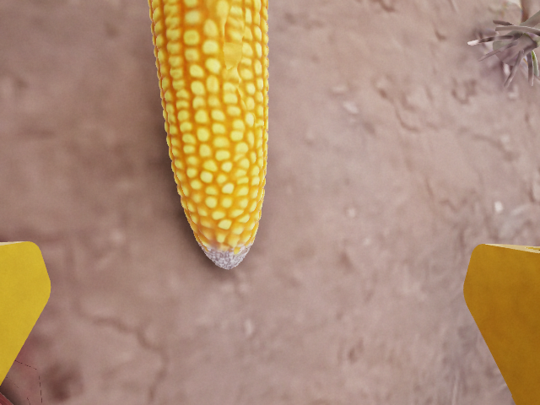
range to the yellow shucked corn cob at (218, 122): 129mm
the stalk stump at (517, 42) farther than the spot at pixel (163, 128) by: 113mm
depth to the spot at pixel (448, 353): 249mm
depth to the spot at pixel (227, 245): 151mm
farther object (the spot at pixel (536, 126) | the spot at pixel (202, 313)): the spot at pixel (536, 126)
